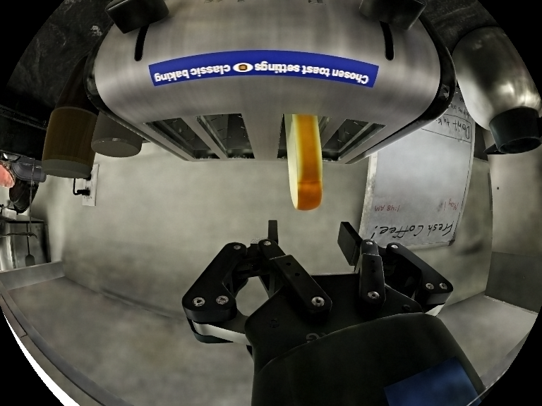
> Checking: how far is pixel x=112, y=313 from my camera right now? Reply in plain English.
The camera sees pixel x=112, y=313 at a depth of 312mm.
> The bread slice @ x=301, y=156 is how far from the camera? Reply in plain English.
The bread slice @ x=301, y=156 has a depth from the camera of 155mm.
> distance camera pixel x=215, y=185
Reply in plain English.
Pixel x=215, y=185 has a depth from the camera of 378mm.
> Give the depth of pixel x=197, y=32 relative to the camera. Reply in plain English.
The distance from the camera to pixel x=197, y=32 is 72mm.
> From the viewpoint of this shot, is pixel x=152, y=132 under 80mm away?
no
> How far are the bread slice @ x=301, y=156 and pixel x=197, y=32 from each other? Reply in plain English.
Between the bread slice @ x=301, y=156 and pixel x=197, y=32, the distance is 116mm.
> Can you tell how far pixel x=315, y=59 is from the camera? Reply in plain English.
The z-distance from the camera to pixel x=315, y=59 is 82mm.
